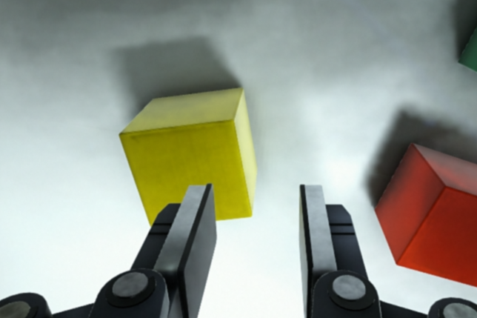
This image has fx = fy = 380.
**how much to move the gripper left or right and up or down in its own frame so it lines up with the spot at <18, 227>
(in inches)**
It's 6.3 inches left and 3.1 inches down.

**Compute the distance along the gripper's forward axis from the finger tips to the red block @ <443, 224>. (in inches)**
Close to 2.0 inches.

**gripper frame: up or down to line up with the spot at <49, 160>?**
Move the gripper down.

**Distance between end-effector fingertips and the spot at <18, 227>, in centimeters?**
20.3 centimeters.

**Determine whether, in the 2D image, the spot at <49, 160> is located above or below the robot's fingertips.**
The spot at <49, 160> appears above the robot's fingertips in the 2D image.

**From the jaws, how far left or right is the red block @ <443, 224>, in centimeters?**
Maybe 8.5 centimeters right.

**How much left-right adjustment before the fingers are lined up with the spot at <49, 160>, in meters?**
0.127 meters left, more or less.

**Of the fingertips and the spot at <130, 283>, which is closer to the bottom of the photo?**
The spot at <130, 283> is closer to the bottom edge than the fingertips.

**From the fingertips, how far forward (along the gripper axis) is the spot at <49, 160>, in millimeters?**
99 millimeters from the fingertips.

